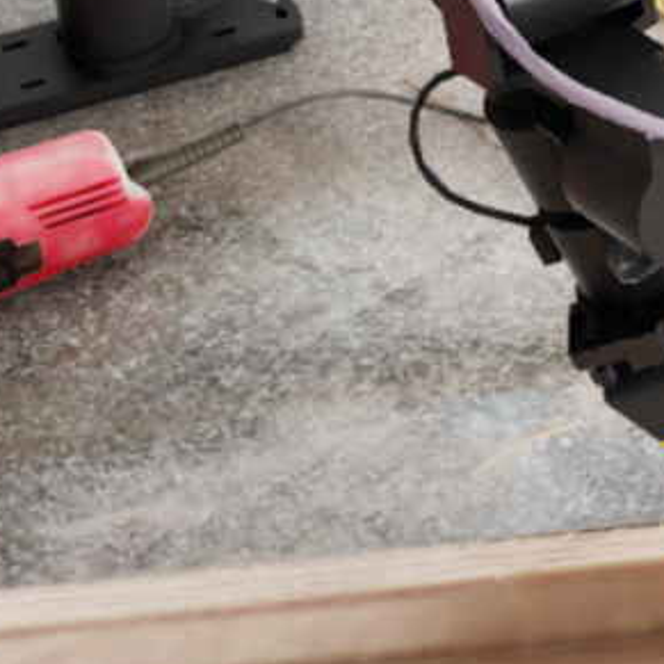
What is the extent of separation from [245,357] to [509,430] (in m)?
0.147

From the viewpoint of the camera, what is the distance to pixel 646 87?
1.370 metres

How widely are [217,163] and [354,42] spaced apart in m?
0.125

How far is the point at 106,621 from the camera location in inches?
58.05

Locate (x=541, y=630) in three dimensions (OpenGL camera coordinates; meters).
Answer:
(0.090, -0.129, -1.489)

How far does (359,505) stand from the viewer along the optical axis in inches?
64.54

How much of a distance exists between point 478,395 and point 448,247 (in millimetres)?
118

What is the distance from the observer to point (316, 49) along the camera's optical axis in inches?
75.85

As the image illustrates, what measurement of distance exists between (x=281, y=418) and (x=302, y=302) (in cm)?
8.9

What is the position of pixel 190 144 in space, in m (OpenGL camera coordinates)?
(-0.074, 0.098, -1.805)

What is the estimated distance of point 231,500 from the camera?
165.0cm

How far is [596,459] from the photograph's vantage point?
1648 millimetres

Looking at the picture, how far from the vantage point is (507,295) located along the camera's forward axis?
174.7cm

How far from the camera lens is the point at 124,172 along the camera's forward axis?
5.807 ft

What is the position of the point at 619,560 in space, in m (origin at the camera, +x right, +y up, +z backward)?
(0.122, -0.097, -1.466)

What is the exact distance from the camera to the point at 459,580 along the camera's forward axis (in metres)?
1.468
